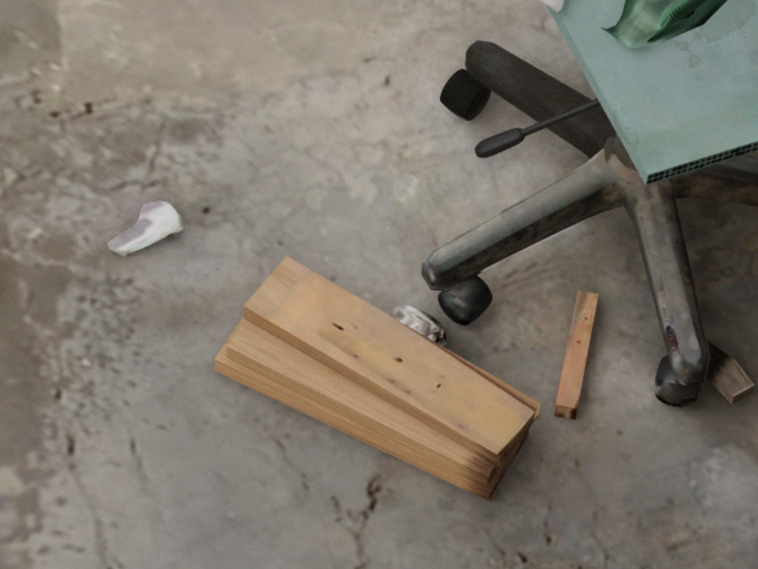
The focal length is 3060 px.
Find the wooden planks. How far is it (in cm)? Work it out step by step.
Position in the image: (486, 423)
Edges: (262, 284), (521, 436)
Apparent span = √((521 - 262)² + (436 - 284)²) = 300 px
Real span ≈ 36.9 cm
Depth = focal length · real span / apparent span = 3060 · 36.9 / 300 = 376.4 cm
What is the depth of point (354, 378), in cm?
362.2
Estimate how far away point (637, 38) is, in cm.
345.8
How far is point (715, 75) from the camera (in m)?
3.454
